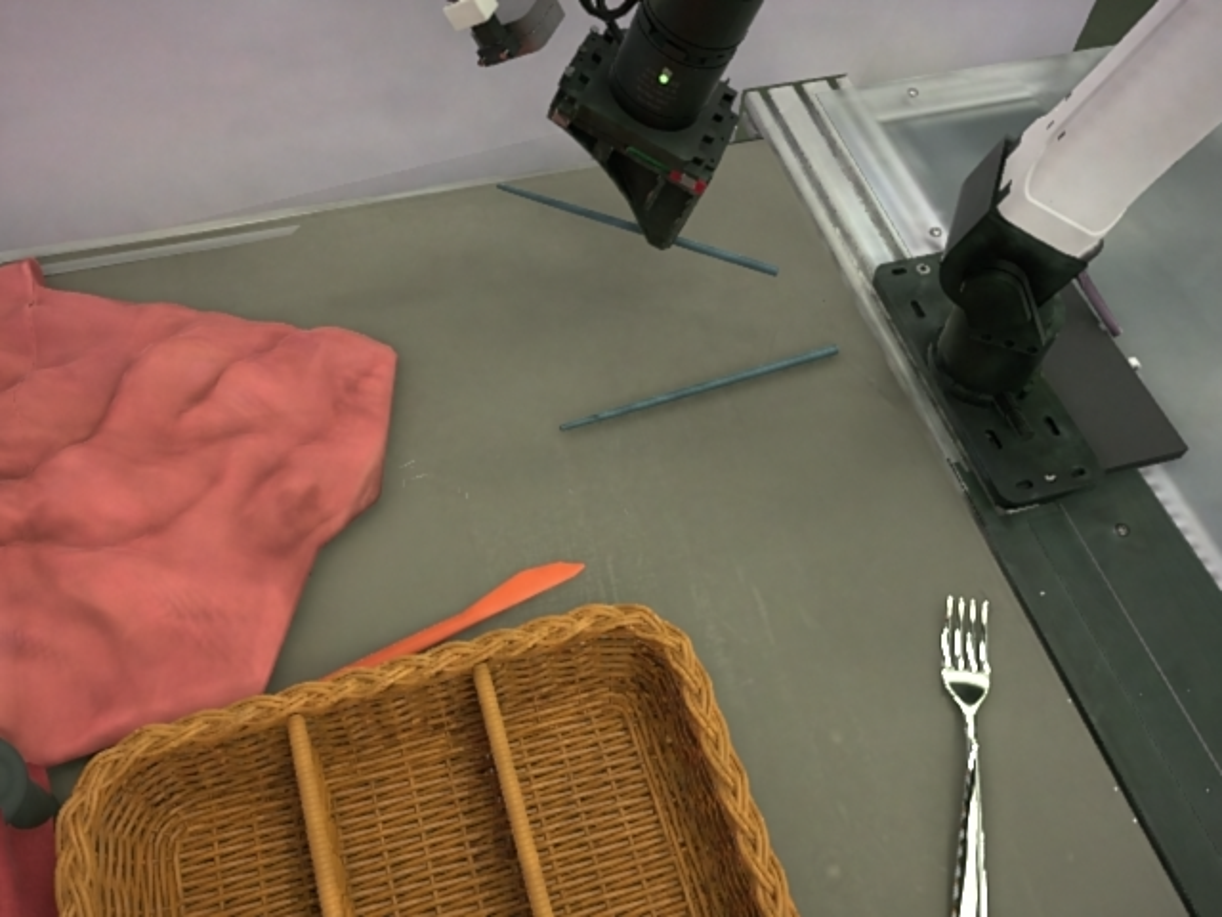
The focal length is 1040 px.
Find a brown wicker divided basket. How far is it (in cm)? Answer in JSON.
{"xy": [724, 818], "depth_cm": 47.8}
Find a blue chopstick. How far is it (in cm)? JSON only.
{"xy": [820, 356], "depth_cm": 69.0}
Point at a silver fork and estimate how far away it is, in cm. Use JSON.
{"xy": [970, 696], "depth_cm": 56.1}
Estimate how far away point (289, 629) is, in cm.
57.6
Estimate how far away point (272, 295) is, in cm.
71.0
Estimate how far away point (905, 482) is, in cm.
64.4
